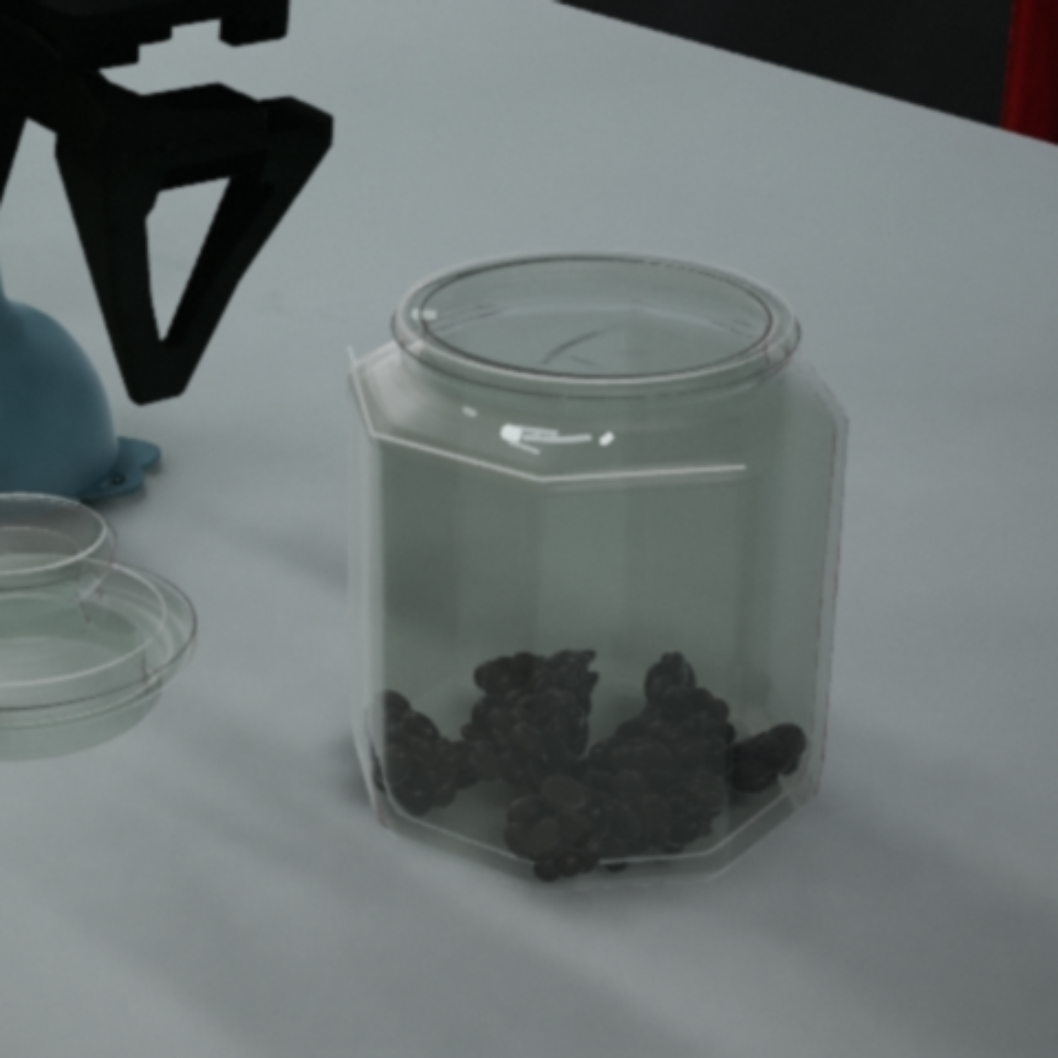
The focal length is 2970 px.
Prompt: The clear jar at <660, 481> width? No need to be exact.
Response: About 12 centimeters

